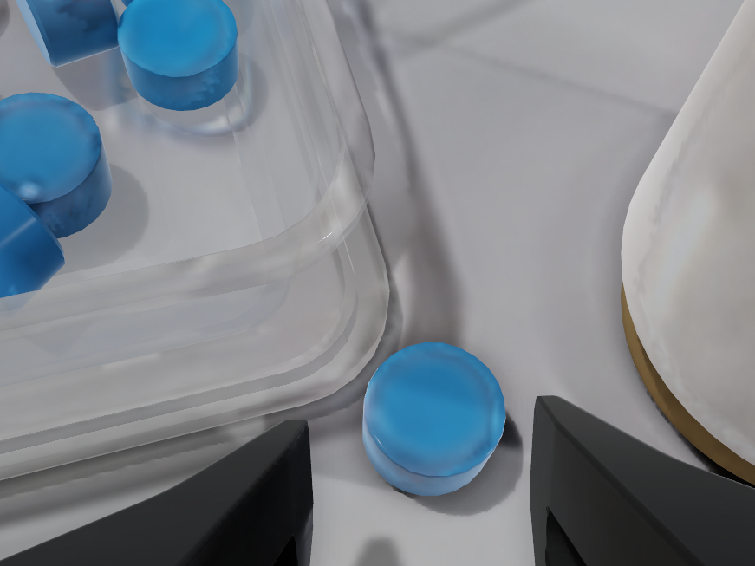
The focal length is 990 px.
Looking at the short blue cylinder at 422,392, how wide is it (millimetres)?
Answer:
About 19 millimetres
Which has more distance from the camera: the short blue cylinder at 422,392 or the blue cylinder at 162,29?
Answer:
The blue cylinder
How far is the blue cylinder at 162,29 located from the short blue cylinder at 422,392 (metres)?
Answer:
About 0.073 metres
